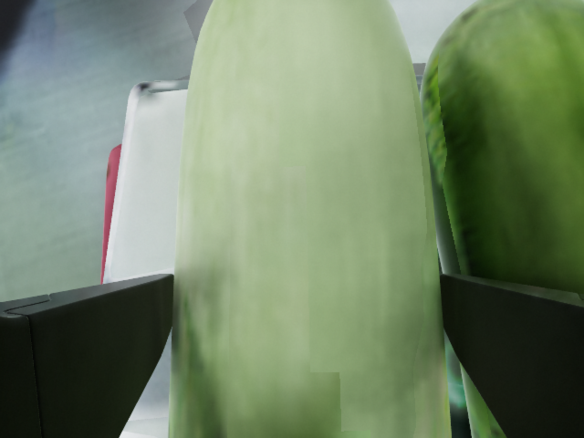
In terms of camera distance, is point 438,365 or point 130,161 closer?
point 438,365

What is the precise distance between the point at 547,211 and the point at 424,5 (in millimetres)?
131

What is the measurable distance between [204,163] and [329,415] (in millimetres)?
57

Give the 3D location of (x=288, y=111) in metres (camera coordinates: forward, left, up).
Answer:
(0.085, 0.001, 0.023)

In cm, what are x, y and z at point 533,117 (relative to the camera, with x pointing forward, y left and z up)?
(10.5, -6.2, 2.6)

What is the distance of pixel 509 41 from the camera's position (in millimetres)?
114

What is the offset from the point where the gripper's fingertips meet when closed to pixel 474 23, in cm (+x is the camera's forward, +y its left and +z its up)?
(1.8, -5.4, 8.0)

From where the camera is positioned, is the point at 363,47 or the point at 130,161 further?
the point at 130,161

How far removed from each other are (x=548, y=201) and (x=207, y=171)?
0.082m

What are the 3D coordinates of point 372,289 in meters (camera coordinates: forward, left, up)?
(0.077, -0.015, -0.013)

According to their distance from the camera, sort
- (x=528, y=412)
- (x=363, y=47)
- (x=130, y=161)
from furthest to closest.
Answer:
(x=130, y=161) > (x=363, y=47) > (x=528, y=412)

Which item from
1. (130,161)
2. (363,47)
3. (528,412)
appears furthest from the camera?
(130,161)

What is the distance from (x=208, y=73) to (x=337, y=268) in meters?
0.057

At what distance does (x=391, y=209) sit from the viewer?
8.3cm

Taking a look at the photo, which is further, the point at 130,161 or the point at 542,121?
the point at 130,161

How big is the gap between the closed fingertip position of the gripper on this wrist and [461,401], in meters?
0.077

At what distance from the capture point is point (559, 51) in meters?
0.108

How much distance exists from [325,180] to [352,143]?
1.0cm

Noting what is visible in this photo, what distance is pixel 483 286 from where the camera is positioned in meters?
0.082

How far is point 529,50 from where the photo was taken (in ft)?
0.362

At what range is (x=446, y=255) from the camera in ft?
0.406

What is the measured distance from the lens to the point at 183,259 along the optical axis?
91mm

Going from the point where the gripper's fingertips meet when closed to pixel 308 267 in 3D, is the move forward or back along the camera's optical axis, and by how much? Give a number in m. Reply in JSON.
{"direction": "back", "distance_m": 0.029}

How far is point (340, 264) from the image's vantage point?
7.7cm

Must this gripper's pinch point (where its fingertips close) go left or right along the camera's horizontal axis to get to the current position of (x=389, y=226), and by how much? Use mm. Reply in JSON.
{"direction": "right", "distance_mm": 18}

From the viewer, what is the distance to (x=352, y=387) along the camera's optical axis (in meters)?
0.072

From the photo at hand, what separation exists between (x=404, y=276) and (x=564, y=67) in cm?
7.4
